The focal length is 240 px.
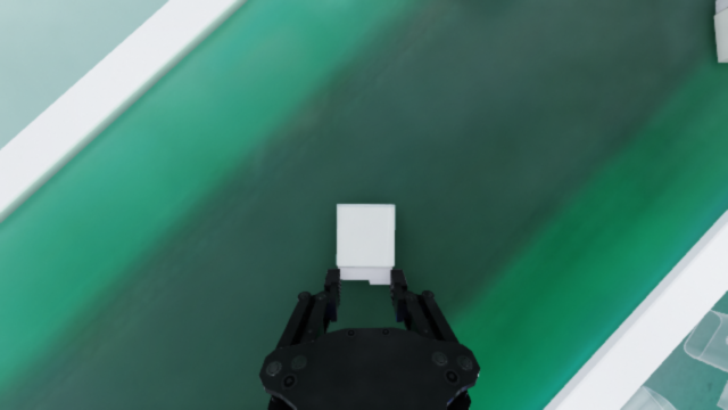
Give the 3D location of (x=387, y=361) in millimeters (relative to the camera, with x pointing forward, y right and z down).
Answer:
(100, 10, 66)

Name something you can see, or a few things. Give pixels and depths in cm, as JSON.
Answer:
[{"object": "rounded rectangular block", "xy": [373, 245], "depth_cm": 16.1}, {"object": "white component", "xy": [378, 278], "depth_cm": 16.2}]

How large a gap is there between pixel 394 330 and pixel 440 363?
2.4cm

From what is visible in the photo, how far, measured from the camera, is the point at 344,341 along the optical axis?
4.27 inches

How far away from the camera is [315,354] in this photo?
0.102 meters

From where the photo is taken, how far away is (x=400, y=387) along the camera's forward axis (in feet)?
0.296

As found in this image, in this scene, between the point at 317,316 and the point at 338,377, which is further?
the point at 317,316

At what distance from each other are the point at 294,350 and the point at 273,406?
2.6cm

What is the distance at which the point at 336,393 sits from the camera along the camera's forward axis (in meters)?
0.088

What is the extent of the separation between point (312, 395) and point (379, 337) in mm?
36

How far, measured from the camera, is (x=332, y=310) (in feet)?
0.458

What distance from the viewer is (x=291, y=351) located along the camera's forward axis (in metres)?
0.104

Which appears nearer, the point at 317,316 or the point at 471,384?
the point at 471,384

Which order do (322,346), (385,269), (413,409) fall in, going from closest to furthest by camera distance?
(413,409)
(322,346)
(385,269)

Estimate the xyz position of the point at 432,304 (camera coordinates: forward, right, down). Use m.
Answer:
(0.134, 0.039, 0.056)

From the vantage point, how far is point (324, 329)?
13.5cm

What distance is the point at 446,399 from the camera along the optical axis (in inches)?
3.41

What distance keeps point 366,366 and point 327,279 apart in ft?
0.205
